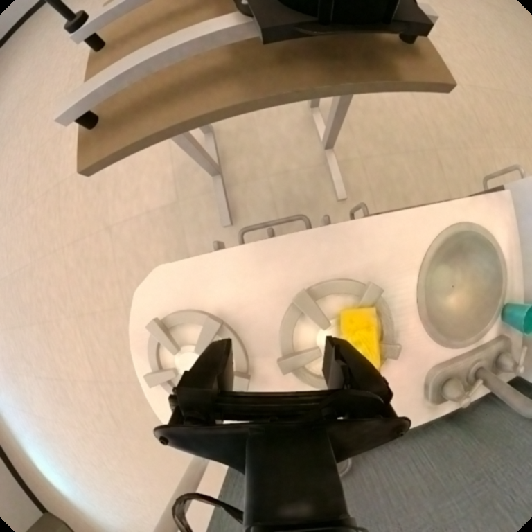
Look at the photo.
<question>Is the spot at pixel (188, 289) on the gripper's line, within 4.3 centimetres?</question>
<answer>no</answer>
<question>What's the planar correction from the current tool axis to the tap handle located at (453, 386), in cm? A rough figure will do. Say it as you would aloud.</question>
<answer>right twenty-two centimetres, down eleven centimetres</answer>
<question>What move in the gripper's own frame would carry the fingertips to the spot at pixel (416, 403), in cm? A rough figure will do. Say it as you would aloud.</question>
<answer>right nineteen centimetres, down fifteen centimetres, forward nine centimetres</answer>
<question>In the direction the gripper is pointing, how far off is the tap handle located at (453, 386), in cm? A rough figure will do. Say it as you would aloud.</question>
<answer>six centimetres</answer>
